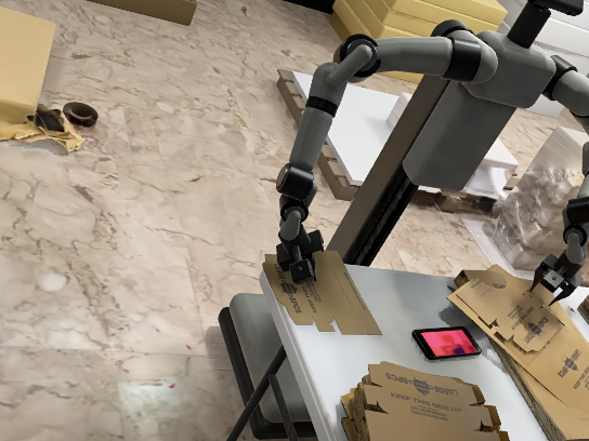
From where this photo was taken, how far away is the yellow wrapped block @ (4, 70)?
Estimated at 9.7 ft.
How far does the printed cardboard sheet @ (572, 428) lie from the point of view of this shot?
The printed cardboard sheet @ (572, 428) sits about 5.0 ft away.
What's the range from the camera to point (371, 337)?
It's roughly 5.1 ft from the lens.
